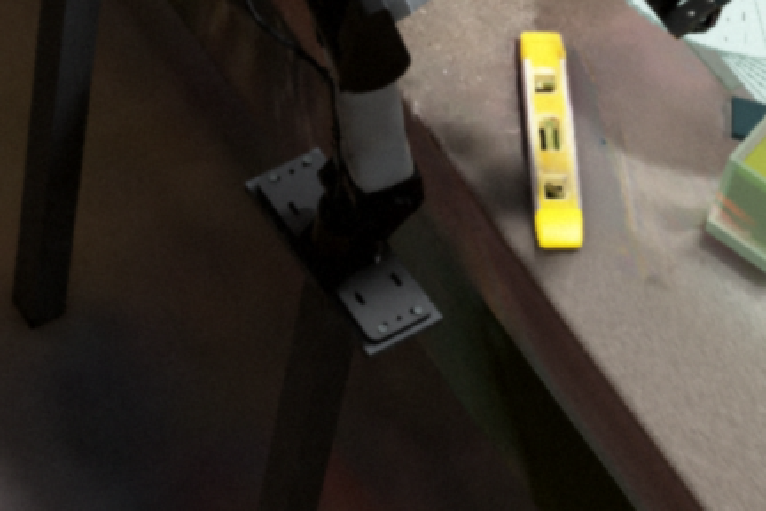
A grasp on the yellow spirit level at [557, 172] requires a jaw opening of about 0.04 m.
